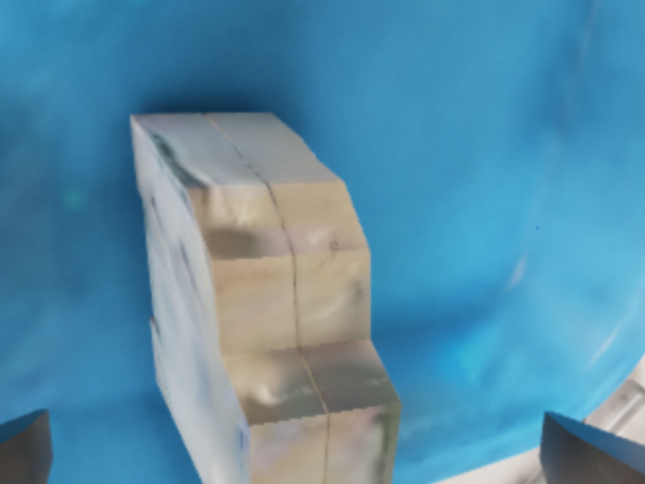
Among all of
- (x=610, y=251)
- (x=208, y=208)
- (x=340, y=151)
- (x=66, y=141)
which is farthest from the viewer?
(x=610, y=251)

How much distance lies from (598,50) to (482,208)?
4.4cm

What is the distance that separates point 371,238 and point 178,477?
0.067 metres

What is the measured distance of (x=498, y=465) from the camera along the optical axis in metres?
0.324

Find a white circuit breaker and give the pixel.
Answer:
[288,394]

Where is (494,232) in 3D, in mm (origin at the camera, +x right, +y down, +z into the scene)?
(41, -2, 256)

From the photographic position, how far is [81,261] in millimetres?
201

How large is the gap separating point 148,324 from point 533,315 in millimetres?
101

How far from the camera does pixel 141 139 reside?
7.23 inches

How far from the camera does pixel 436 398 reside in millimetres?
257

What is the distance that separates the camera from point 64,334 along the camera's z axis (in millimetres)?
209

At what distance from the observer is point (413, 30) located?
8.23 inches

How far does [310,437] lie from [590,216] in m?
0.109

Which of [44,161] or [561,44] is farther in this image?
[561,44]

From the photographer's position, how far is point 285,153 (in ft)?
0.602

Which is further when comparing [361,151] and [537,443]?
[537,443]

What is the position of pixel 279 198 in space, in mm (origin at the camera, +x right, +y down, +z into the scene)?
(-7, -7, 170)

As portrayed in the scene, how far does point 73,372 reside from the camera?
216 millimetres
